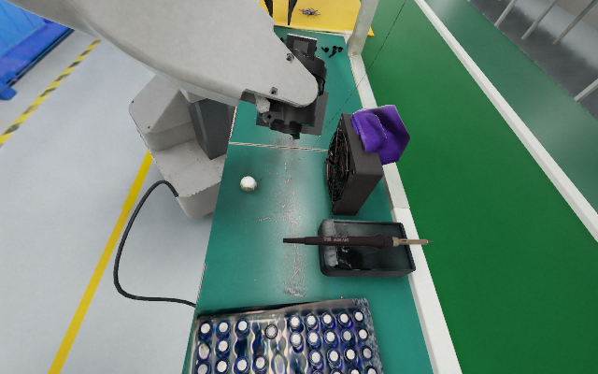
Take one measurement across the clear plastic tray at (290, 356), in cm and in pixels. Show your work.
True size ≈ 22.1 cm
Edge pixels: (190, 336), (375, 336)
Size in the image = 375 - 190 = 185 px
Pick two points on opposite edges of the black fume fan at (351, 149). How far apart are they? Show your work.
True size ≈ 15.2 cm
Edge pixels: (348, 113), (358, 210)
Size in the image = √((358 - 348)² + (210 - 113)²) = 98 px
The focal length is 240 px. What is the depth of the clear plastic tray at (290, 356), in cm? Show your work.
Distance from the camera = focal length × true size / size in the image = 240 × 22.1 / 185 = 28.7 cm
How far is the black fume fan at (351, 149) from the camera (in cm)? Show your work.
Distance from the camera = focal length × true size / size in the image = 240 × 15.2 / 98 = 37.2 cm
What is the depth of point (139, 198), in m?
1.17
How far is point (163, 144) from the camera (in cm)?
102.1
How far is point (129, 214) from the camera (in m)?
1.12
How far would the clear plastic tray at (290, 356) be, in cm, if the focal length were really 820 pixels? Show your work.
Distance from the camera = focal length × true size / size in the image = 820 × 22.1 / 185 = 98.0 cm
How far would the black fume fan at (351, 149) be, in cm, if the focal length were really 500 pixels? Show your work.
Distance from the camera = focal length × true size / size in the image = 500 × 15.2 / 98 = 77.6 cm
